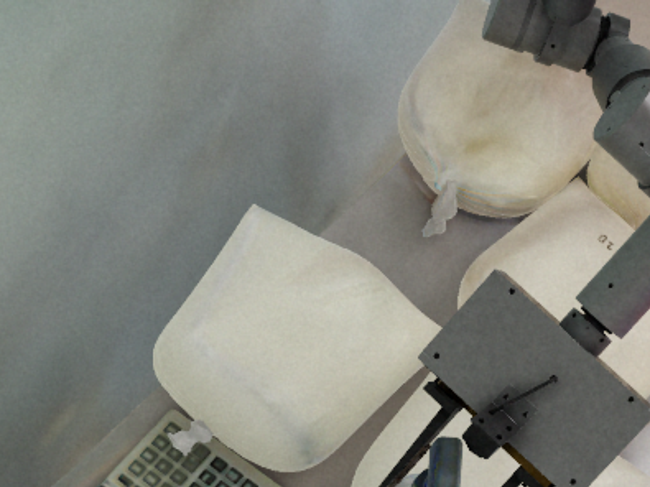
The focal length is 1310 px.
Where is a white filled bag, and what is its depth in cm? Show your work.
Pixel: (241, 341)
Edge pixels: (224, 444), (358, 255)
Span in the image = √((358 - 224)² + (444 - 255)²) = 232 px
Actual span ≈ 21.8 cm
Depth = focal length × actual span / span in the image = 1310 × 21.8 / 232 = 123.1 cm
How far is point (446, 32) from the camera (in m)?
1.39
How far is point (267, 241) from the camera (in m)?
1.27
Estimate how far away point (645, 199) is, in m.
1.30
